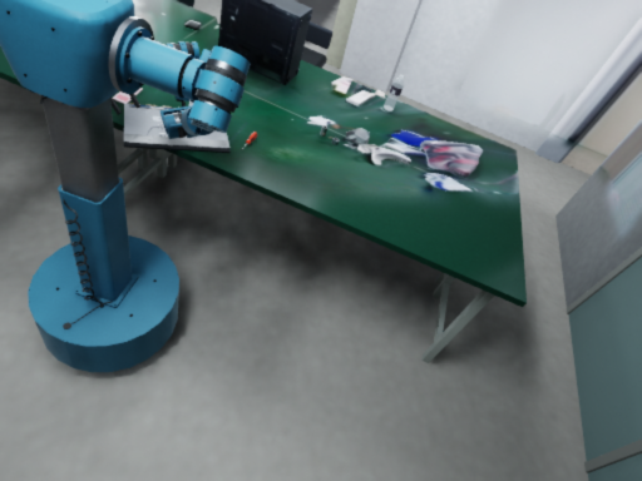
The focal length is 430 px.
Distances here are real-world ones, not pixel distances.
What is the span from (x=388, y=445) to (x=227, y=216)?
1523 millimetres

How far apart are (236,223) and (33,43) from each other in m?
1.657

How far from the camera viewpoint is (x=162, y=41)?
2.278 m

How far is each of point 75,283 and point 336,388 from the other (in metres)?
1.229

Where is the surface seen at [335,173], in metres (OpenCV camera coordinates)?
(0.064, -0.299, 1.919)

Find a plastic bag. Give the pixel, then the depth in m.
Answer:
[457,158], 2.163 m

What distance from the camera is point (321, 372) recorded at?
2079 mm

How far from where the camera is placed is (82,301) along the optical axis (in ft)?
5.573

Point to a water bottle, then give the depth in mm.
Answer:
(390, 103), 2382 mm

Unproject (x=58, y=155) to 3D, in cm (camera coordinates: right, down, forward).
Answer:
(-75.2, -24.2, 123.2)

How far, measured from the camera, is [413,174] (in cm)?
207.2

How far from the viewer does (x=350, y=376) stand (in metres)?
2.106

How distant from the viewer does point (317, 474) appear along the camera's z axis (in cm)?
177.7

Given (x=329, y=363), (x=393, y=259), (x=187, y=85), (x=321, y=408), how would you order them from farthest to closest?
(x=393, y=259)
(x=329, y=363)
(x=321, y=408)
(x=187, y=85)

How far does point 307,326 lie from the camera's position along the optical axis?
223.0cm

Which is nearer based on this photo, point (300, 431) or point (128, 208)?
point (300, 431)

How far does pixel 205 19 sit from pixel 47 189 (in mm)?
1342

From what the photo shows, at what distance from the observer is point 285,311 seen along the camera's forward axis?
225.4 centimetres

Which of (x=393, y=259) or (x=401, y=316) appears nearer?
(x=401, y=316)
